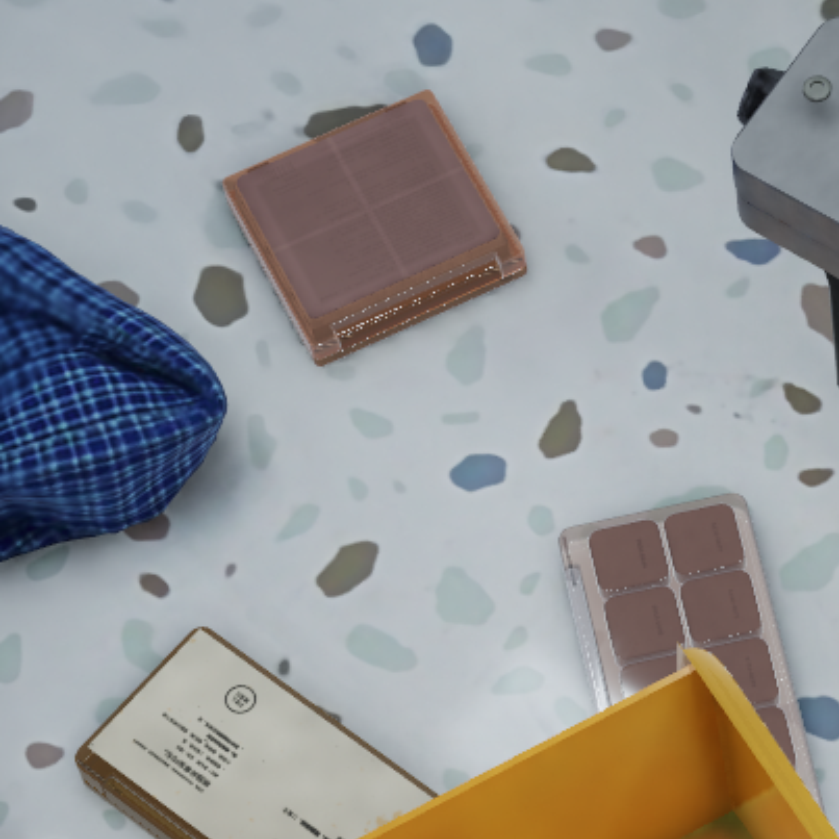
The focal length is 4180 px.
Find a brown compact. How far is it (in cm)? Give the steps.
Location: (348, 277)
Opposite edges: (266, 275), (482, 178)
Apparent span = √((482 − 266)² + (275 − 178)²) = 237 px
Real span ≈ 6.8 cm
Distance = focal length × real span ÷ apparent span = 4180 × 6.8 ÷ 237 = 119.9 cm
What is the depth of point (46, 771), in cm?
111.7
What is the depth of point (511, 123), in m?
1.212
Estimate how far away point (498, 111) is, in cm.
121.5
